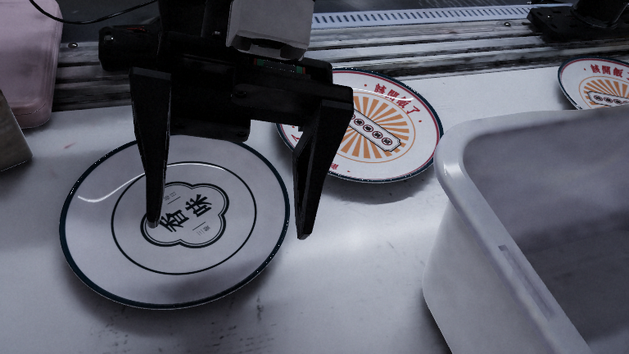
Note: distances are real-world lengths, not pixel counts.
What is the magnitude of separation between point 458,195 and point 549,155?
121 mm

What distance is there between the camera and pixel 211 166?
411mm

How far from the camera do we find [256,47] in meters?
0.20

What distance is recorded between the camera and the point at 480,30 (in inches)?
26.10

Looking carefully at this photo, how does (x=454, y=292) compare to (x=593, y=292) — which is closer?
(x=454, y=292)

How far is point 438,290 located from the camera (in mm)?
311

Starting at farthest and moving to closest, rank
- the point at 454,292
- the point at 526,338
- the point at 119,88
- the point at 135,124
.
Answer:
the point at 119,88
the point at 454,292
the point at 135,124
the point at 526,338

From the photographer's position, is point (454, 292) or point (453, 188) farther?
point (454, 292)

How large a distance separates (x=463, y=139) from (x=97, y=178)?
0.30 metres

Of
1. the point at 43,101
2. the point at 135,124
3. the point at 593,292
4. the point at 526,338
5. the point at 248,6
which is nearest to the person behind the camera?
the point at 248,6

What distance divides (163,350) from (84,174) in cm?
16.4

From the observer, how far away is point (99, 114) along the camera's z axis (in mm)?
450

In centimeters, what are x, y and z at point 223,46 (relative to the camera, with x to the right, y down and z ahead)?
(-5.1, -7.4, 24.9)

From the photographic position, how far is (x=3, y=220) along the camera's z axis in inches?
14.00

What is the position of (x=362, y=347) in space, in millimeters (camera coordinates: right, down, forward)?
(35, 124, 321)

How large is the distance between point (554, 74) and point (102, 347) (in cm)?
61.9

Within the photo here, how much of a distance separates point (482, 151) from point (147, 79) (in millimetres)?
203

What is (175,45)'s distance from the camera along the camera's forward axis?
0.803 ft

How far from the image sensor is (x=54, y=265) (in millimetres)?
336

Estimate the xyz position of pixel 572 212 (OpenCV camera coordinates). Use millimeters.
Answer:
(229, 32, 393)

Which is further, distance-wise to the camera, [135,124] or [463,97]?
[463,97]

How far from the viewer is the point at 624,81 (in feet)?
1.98

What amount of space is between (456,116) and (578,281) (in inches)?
8.68
